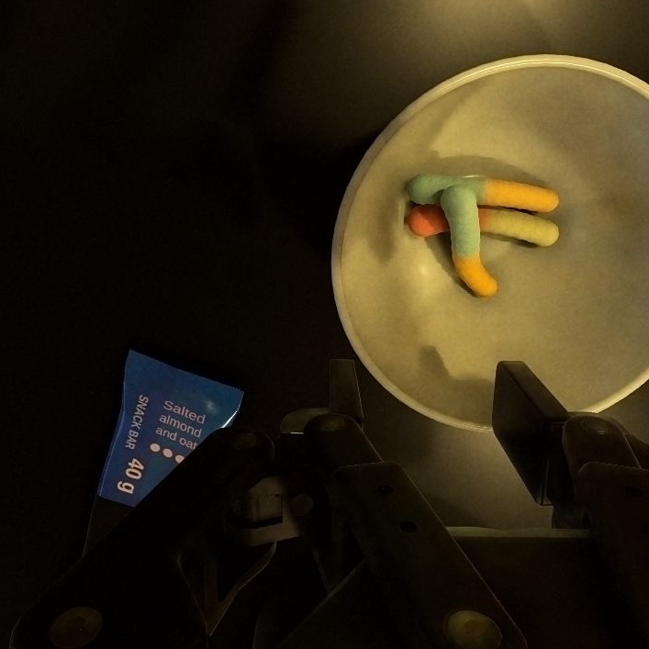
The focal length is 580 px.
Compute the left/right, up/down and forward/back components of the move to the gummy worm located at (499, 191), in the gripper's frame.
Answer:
Right by 32 mm, up by 52 mm, forward by 50 mm.
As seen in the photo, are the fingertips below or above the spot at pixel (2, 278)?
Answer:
Below.
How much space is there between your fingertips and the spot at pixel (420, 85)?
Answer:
About 117 mm.
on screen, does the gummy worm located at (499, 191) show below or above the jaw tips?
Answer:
Above.
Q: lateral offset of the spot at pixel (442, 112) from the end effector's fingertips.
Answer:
Right by 9 mm.
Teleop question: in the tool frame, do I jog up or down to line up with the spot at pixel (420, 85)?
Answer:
Up.
